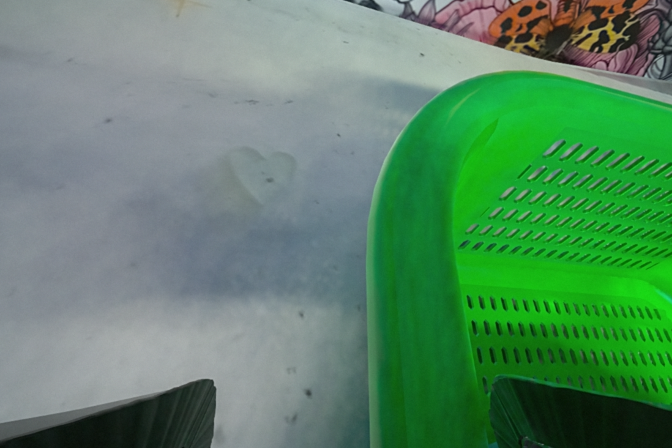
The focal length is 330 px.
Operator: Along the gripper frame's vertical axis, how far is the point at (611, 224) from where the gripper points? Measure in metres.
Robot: up 0.037
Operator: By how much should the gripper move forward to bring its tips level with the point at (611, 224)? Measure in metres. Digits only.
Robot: 0.078
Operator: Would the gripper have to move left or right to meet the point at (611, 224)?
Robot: right
